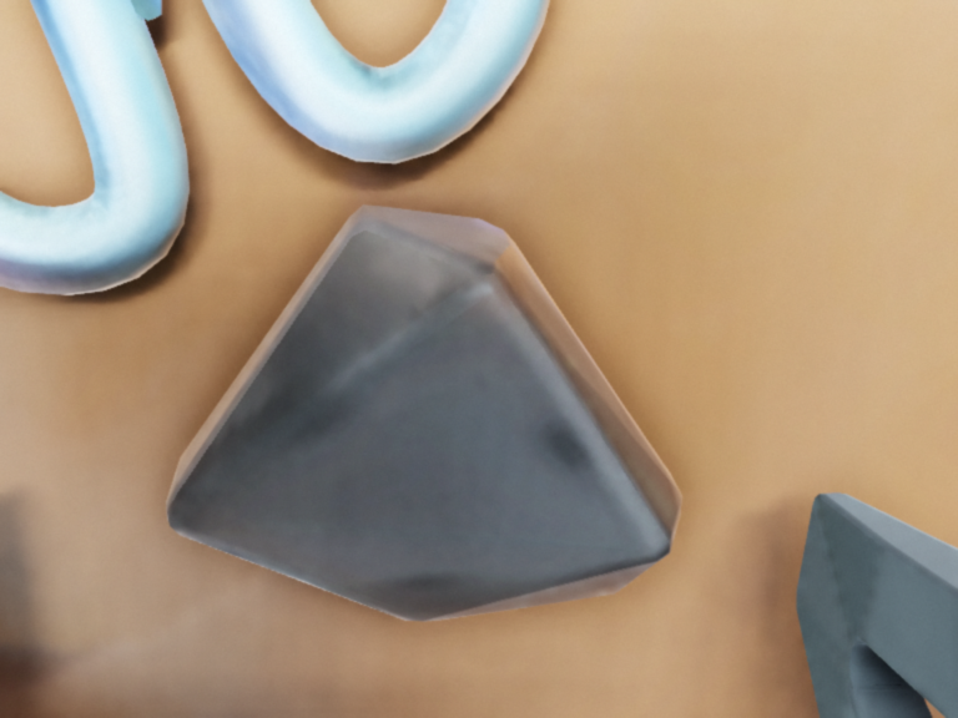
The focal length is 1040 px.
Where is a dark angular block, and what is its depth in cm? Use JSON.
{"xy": [407, 374], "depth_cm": 9.3}
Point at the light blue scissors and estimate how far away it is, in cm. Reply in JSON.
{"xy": [38, 256], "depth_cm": 9.8}
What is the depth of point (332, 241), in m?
0.104
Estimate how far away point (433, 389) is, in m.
0.093
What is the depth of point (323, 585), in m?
0.110
